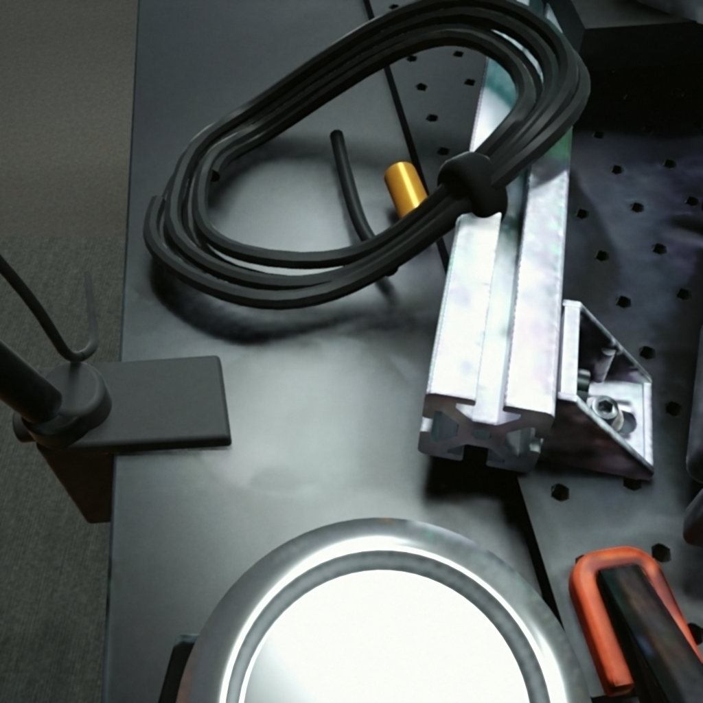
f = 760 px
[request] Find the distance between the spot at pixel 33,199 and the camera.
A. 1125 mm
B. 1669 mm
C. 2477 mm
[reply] B.
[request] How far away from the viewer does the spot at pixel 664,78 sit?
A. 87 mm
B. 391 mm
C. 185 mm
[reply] B.
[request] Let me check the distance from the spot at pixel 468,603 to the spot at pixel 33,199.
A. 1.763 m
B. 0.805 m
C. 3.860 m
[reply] A.
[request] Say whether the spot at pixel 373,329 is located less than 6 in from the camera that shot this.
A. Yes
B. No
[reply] B.
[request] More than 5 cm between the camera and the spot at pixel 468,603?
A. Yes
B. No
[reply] A.
